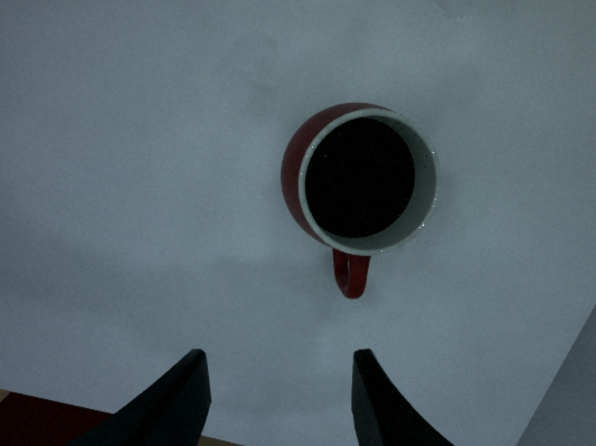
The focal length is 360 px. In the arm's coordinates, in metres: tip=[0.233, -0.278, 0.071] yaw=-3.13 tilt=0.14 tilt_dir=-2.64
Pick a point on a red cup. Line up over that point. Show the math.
Red cup: at (359, 188)
Where the gripper would land: (274, 250)
Gap right in the image ≈ 0.052 m
Gap up in the image ≈ 0.053 m
Image right, in the arm's axes = (cos(yaw), sin(yaw)) = (cos(-3.13), sin(-3.13)) = (-1.000, -0.012)
Image up, in the arm's axes = (-sin(yaw), cos(yaw)) = (0.012, -1.000)
Move = gap right × image right + gap up × image up = 0.052 × (-1.000, -0.012) + 0.053 × (0.012, -1.000) = (-0.051, -0.054) m
New position = tip + move = (0.233, -0.278) + (-0.051, -0.054) = (0.182, -0.332) m
Distance to move = √((-0.051)² + (-0.054)²) = 0.074 m
Lined up before moving (within 0.02 m)? 0.074 ≥ 0.02, so no
